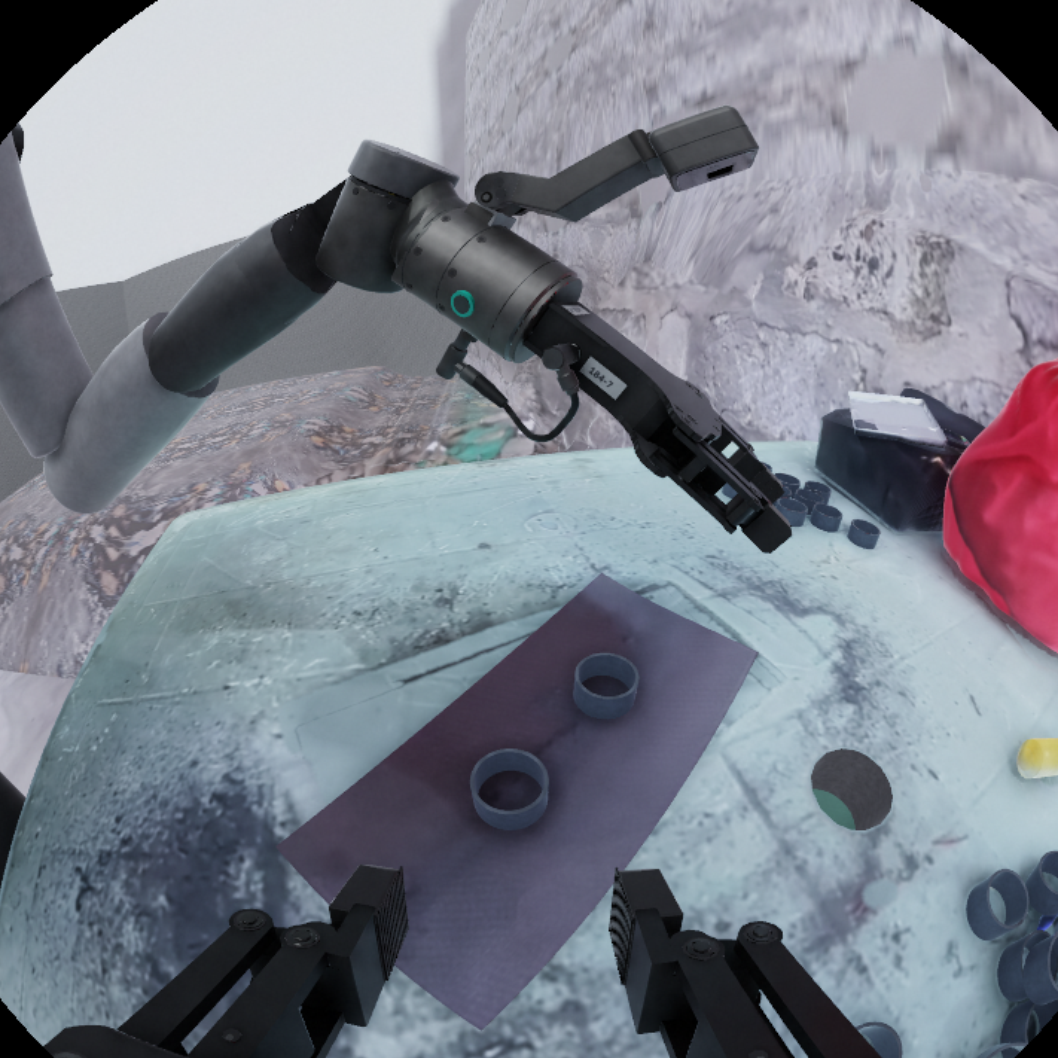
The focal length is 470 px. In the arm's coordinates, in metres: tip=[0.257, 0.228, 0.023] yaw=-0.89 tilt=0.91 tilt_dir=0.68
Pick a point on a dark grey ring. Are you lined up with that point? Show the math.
Dark grey ring: at (600, 707)
Going straight down, the gripper lands at: (517, 956)
Gap right in the image ≈ 0.034 m
Gap up in the image ≈ 0.106 m
Image right, in the arm's axes = (cos(yaw), sin(yaw)) = (cos(-0.89), sin(-0.89)) = (0.629, -0.777)
Image up, in the arm's axes = (-sin(yaw), cos(yaw)) = (0.777, 0.629)
Move = gap right × image right + gap up × image up = 0.034 × (0.629, -0.777) + 0.106 × (0.777, 0.629) = (0.104, 0.040) m
Target = tip + move = (0.257, 0.228) + (0.104, 0.040) = (0.361, 0.268) m
Length of the move = √(0.104² + 0.040²) = 0.111 m
Lined up (within 0.02 m)? 0.111 ≥ 0.02, so no
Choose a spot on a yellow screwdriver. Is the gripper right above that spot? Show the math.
Yellow screwdriver: at (1028, 756)
Going straight down, the gripper lands at: (517, 956)
Gap right in the image ≈ 0.266 m
Gap up in the image ≈ 0.030 m
Image right, in the arm's axes = (cos(yaw), sin(yaw)) = (cos(-0.89), sin(-0.89)) = (0.629, -0.777)
Image up, in the arm's axes = (-sin(yaw), cos(yaw)) = (0.777, 0.629)
Move = gap right × image right + gap up × image up = 0.266 × (0.629, -0.777) + 0.030 × (0.777, 0.629) = (0.191, -0.188) m
Target = tip + move = (0.257, 0.228) + (0.191, -0.188) = (0.448, 0.040) m
Length of the move = √(0.191² + (-0.188)²) = 0.268 m
Lined up (within 0.02 m)? 0.268 ≥ 0.02, so no
